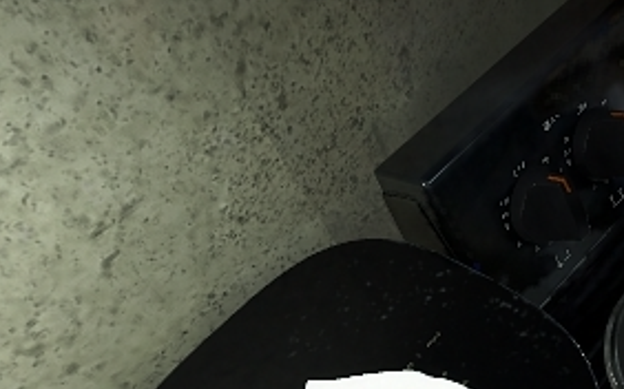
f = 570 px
Measured from the camera, the surface at (346, 25) is 42.5cm away.
Measured from the camera, the surface at (138, 250) is 39.1cm away.
The 3D distance between the surface at (589, 104) and the surface at (34, 275) comes to 37.7cm.
Depth-wise, of the surface at (406, 118) and the surface at (34, 275), the nearer is the surface at (34, 275).
From the look of it, the surface at (600, 89) is 40.6cm from the camera.
The surface at (428, 200) sits 35.9cm from the camera.
The distance between the lens and the surface at (589, 104) is 40.2cm.
